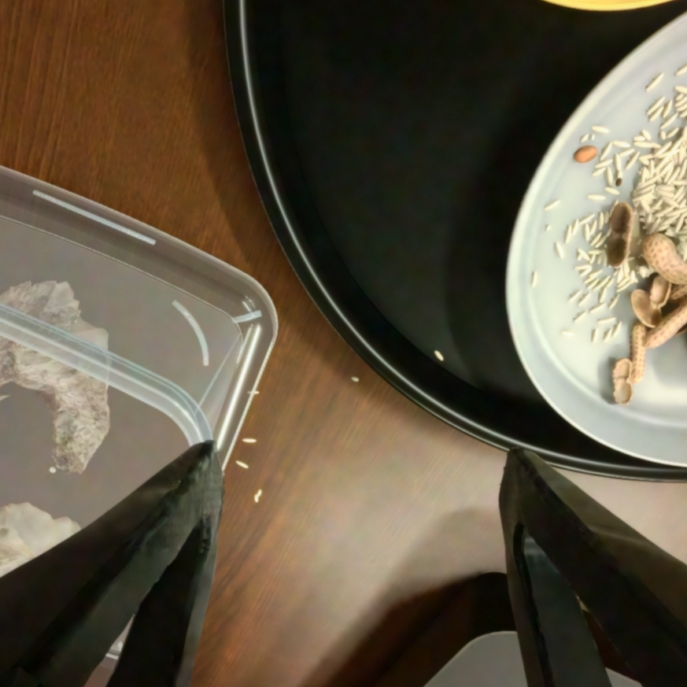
Pixel (x=353, y=20) sits 194 mm from the camera.
Seen from the camera, of the oval plate at (x=666, y=421) and pixel (x=645, y=126) the further one is the oval plate at (x=666, y=421).
Of pixel (x=493, y=9) and pixel (x=220, y=124), the shallower in depth is pixel (x=493, y=9).
The distance between the lens and the peanut shell at (x=677, y=274) is 209 mm.
The distance between the lens and pixel (x=318, y=266) is 217 mm.
From the lens, pixel (x=607, y=25) is about 188 mm away.
The distance from the camera to pixel (x=606, y=1) comes out to 151 mm.
